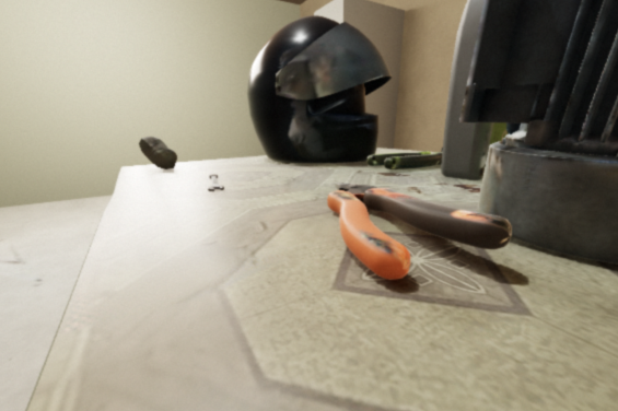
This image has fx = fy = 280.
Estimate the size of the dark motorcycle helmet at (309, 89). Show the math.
True span: about 29.4 cm
Edge pixels: (247, 89), (377, 89)
Apparent span = 377 - 247 = 130 px
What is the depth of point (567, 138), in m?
0.152
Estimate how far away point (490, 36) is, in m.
0.160
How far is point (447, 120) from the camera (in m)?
0.369
